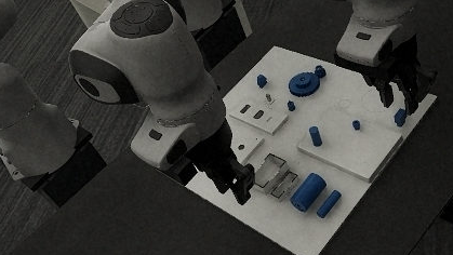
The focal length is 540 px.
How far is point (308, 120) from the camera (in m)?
1.018
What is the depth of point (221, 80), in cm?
119.2
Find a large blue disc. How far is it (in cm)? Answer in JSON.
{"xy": [298, 84], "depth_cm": 106.4}
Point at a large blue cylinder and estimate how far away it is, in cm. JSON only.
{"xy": [306, 190], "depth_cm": 87.0}
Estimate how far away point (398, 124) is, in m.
0.938
